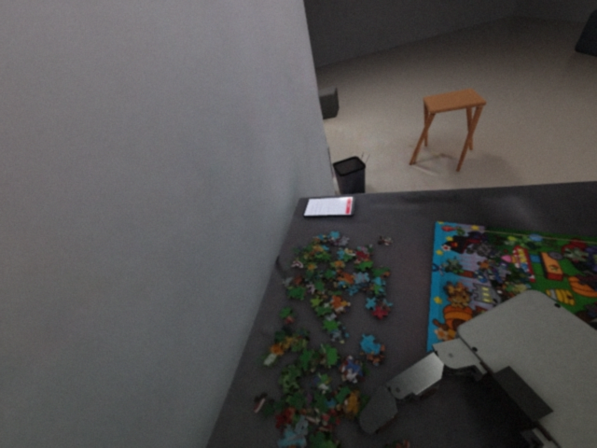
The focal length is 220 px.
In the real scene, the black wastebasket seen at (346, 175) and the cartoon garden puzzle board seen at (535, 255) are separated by 127.9 cm, point to point.
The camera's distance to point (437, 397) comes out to 29.5 cm.
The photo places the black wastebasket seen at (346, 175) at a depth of 160.4 cm.
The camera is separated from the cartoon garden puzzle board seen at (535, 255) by 39.6 cm.
